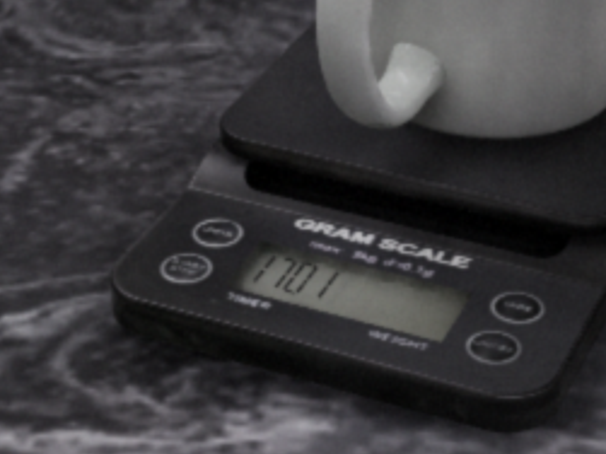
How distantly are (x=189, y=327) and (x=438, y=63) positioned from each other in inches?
4.16

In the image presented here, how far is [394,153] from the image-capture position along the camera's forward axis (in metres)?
0.529

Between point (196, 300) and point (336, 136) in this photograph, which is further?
point (336, 136)

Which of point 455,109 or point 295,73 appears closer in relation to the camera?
point 455,109

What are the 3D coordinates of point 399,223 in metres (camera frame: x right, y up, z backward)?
(0.028, 0.001, -0.531)

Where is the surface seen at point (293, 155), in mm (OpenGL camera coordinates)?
(-3, 21, -531)

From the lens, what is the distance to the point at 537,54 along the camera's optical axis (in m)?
0.517

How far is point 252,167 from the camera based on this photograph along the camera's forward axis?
545mm

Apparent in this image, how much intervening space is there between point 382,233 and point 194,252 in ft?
0.176

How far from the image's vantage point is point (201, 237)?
0.518 metres

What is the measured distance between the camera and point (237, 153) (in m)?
0.540

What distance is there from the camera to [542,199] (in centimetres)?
50.7

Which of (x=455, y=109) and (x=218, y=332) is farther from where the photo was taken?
(x=455, y=109)

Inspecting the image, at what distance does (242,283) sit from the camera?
50.5 cm

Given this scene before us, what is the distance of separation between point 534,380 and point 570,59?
0.107 meters

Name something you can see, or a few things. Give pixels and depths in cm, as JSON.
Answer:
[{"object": "black scale", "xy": [346, 303], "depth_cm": 49.7}]

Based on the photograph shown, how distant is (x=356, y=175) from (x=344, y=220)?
1.4cm

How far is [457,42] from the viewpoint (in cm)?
51.6
